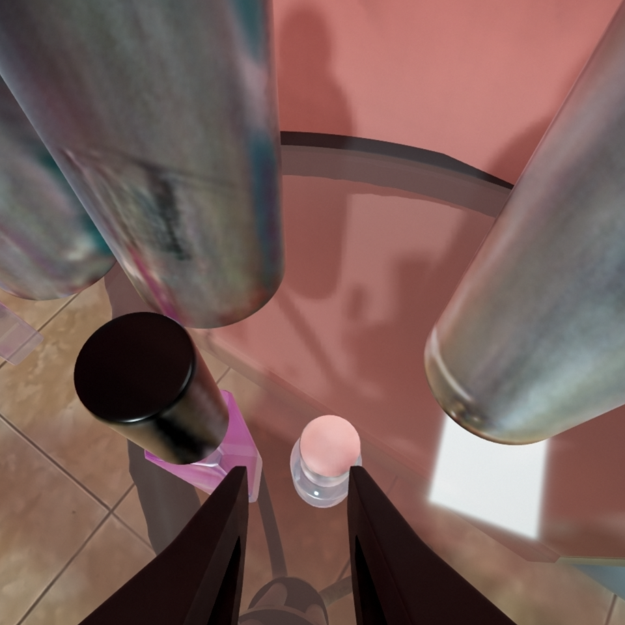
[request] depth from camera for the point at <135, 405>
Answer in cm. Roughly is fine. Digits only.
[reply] 6
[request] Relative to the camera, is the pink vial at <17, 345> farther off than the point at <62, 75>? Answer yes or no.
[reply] Yes
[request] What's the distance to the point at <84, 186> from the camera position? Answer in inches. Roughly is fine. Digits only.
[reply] 5
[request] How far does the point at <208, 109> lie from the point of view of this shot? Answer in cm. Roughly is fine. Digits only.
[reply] 11
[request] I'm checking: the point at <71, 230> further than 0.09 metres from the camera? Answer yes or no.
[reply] Yes
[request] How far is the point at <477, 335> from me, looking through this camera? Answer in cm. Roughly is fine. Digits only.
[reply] 14
